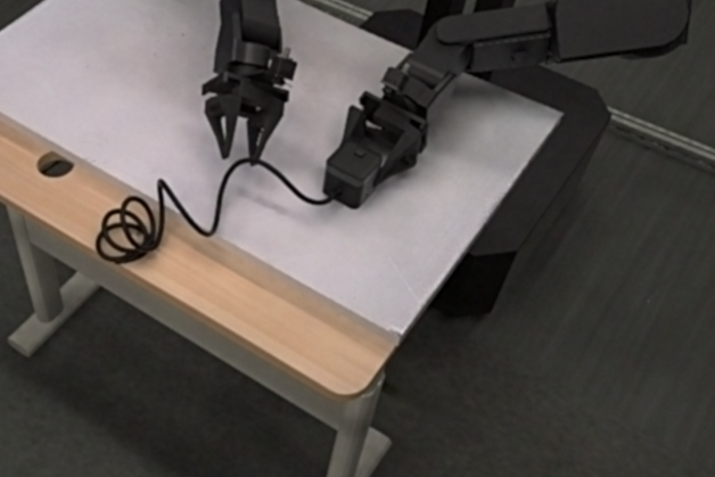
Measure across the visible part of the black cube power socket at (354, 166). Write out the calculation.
Physical size ≈ 8.0 cm
Edges: (337, 201), (365, 147)
Size in the image = sqrt((365 - 337)^2 + (201 - 147)^2) = 61 px
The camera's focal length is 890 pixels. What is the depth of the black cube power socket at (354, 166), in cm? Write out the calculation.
Depth = focal length * physical size / size in the image = 890 * 8.0 / 61 = 116.7 cm
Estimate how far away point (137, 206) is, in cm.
123.0
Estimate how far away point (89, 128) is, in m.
1.289
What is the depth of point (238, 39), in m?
1.155
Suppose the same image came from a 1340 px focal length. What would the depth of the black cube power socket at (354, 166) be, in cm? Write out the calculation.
Depth = focal length * physical size / size in the image = 1340 * 8.0 / 61 = 175.7 cm
